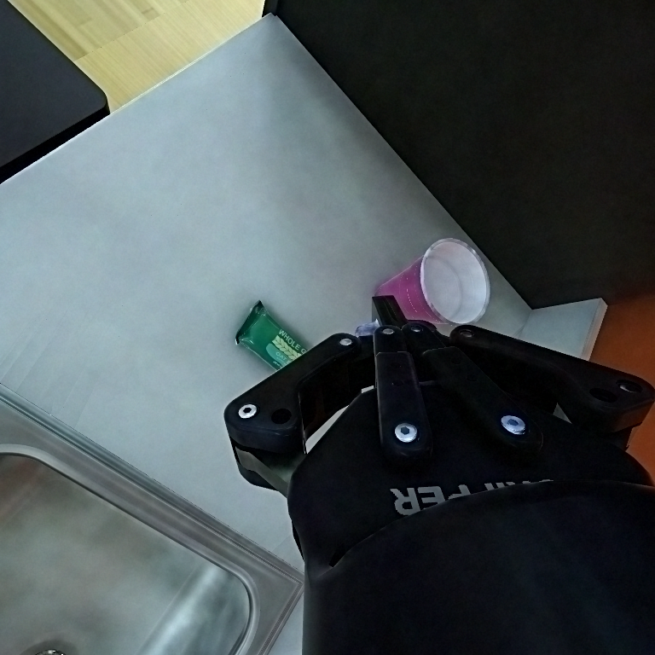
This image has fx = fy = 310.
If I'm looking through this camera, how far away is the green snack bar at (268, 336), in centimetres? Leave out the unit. 33.0
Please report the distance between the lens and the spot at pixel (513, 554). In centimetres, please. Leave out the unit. 3.4
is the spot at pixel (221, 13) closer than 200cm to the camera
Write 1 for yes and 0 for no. 1
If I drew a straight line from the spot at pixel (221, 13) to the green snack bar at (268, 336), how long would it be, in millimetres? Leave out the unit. 1711
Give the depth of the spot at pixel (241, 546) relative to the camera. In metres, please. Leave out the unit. 0.314
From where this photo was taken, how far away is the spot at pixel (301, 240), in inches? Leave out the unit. 15.1
